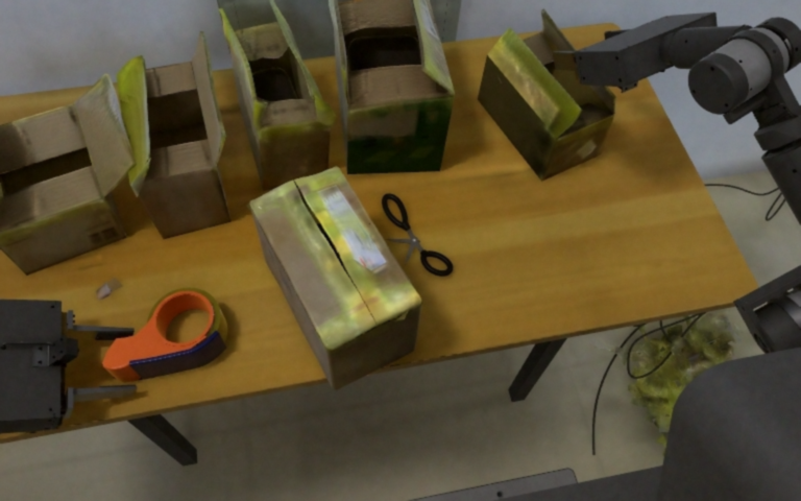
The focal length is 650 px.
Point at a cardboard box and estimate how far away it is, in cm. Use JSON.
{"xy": [314, 241], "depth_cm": 80.0}
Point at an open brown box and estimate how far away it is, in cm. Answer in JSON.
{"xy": [37, 161], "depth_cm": 93.2}
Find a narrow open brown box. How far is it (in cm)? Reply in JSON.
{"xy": [304, 127], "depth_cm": 94.2}
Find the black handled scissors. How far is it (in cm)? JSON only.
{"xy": [393, 197], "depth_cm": 102.0}
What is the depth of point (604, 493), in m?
0.32
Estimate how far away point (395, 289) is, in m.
0.78
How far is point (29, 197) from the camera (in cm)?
89.5
